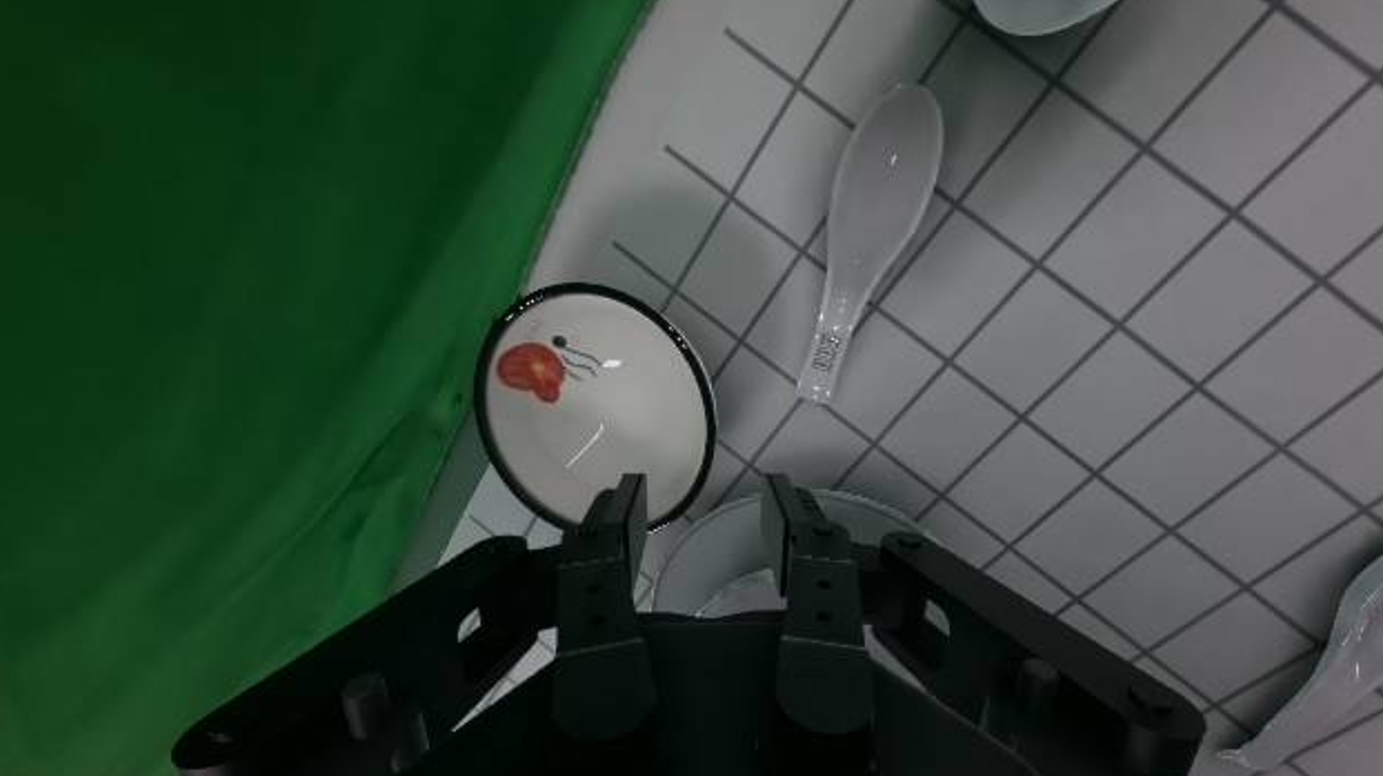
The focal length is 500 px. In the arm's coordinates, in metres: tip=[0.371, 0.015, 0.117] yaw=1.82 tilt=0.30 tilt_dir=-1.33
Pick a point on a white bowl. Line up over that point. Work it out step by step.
White bowl: at (603, 361)
Going straight down, the gripper lands at: (760, 428)
Gap right in the picture ≈ -0.078 m
Gap up in the picture ≈ 0.029 m
Picture right, in the arm's axes = (cos(yaw), sin(yaw)) = (cos(1.82), sin(1.82)) = (-0.247, 0.969)
Picture up, in the arm's axes = (-sin(yaw), cos(yaw)) = (-0.969, -0.247)
Move = gap right × picture right + gap up × picture up = -0.078 × (-0.247, 0.969) + 0.029 × (-0.969, -0.247) = (-0.009, -0.083) m
Goal = tip + move = (0.371, 0.015) + (-0.009, -0.083) = (0.362, -0.068) m
Distance to move = √((-0.009)² + (-0.083)²) = 0.083 m
Lined up before moving (within 0.02 m)? 0.083 ≥ 0.02, so no
